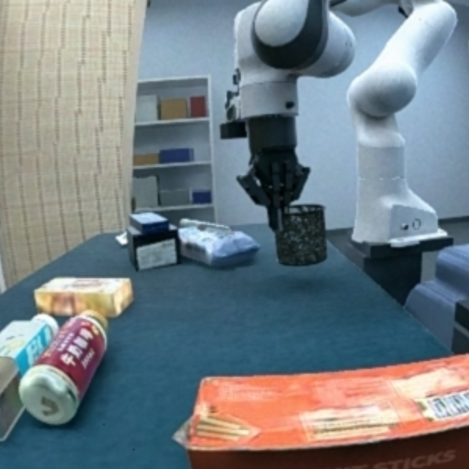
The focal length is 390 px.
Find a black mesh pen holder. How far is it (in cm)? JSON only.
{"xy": [286, 257], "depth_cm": 59.9}
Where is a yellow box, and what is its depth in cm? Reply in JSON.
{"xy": [74, 289], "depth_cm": 51.5}
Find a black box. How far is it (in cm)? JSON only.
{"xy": [149, 247], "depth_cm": 75.0}
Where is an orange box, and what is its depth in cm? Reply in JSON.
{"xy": [427, 422], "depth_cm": 20.8}
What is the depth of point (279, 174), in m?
0.576
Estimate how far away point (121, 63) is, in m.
1.202
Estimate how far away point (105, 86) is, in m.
1.181
